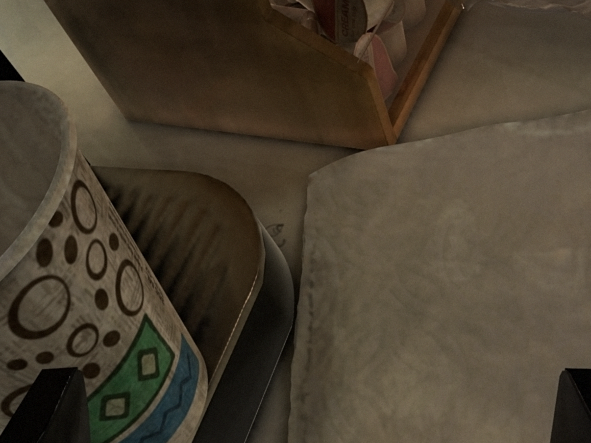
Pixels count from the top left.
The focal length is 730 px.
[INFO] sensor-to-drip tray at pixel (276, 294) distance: 294 millimetres
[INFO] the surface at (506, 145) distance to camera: 321 millimetres
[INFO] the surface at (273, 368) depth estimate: 292 millimetres
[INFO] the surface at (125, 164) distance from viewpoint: 414 millimetres
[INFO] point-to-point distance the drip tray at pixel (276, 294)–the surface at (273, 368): 29 millimetres
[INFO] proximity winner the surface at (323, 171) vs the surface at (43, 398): the surface at (43, 398)
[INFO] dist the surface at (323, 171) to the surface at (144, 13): 115 millimetres
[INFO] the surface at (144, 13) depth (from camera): 349 millimetres
